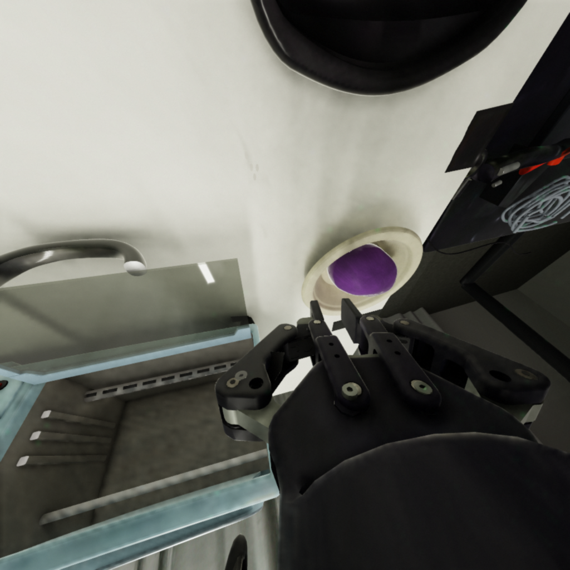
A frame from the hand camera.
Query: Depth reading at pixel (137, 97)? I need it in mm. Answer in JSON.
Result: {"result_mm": 110}
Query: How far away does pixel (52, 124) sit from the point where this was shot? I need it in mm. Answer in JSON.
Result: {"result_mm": 110}
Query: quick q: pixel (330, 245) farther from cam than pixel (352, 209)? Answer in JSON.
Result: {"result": true}
